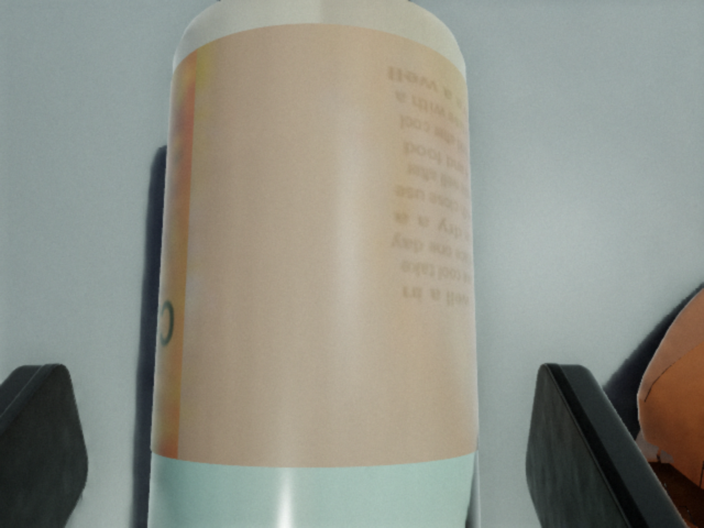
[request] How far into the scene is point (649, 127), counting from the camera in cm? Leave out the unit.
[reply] 13.7
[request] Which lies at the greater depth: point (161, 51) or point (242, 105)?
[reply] point (161, 51)
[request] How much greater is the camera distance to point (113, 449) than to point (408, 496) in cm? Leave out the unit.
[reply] 4.6
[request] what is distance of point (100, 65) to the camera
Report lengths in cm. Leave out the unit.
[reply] 13.6
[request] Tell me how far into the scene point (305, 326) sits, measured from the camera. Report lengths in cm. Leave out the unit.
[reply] 7.6
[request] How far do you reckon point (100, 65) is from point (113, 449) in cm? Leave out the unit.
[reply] 8.3
